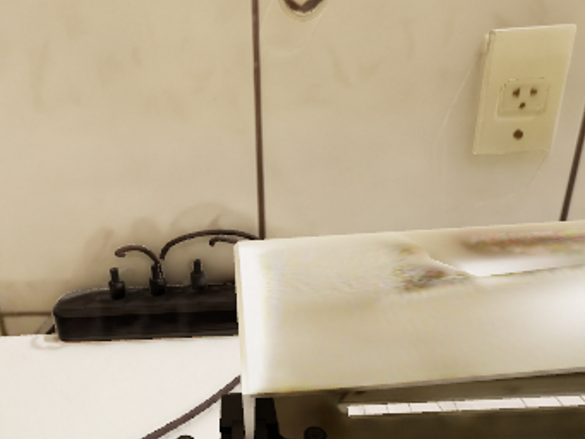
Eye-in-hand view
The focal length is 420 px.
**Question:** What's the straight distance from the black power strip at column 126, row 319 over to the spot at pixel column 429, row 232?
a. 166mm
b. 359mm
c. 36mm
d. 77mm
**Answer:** b

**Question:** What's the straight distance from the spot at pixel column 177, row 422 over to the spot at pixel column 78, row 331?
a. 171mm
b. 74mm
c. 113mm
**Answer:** a

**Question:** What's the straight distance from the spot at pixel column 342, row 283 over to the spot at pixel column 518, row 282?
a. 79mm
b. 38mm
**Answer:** b

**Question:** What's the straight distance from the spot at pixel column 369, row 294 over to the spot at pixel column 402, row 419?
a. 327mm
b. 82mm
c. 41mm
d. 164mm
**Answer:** d

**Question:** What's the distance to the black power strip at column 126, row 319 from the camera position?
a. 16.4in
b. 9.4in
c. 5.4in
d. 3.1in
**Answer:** a

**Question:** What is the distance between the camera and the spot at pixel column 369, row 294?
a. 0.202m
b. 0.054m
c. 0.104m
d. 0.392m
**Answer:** c

